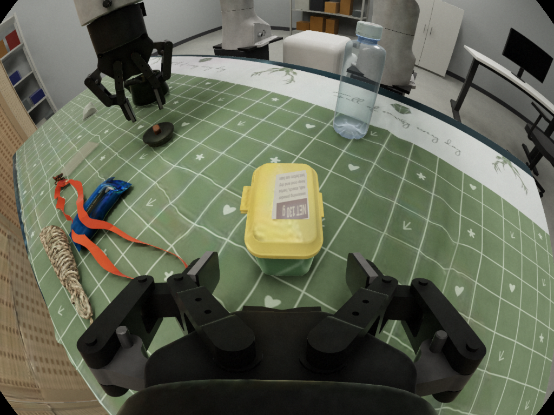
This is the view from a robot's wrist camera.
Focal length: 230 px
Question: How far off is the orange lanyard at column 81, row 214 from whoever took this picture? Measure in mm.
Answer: Roughly 225 millimetres from the viewpoint.

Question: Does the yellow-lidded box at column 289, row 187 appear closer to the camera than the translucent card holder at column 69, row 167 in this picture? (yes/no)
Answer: yes

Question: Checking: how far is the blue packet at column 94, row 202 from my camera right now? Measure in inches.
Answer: I'd say 9.4 inches.

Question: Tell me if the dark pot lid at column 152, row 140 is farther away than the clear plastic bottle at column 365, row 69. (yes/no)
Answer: yes

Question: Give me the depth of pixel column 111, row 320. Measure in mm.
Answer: Close to 62 millimetres.

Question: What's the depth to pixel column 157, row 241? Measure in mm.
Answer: I'd estimate 235 millimetres.

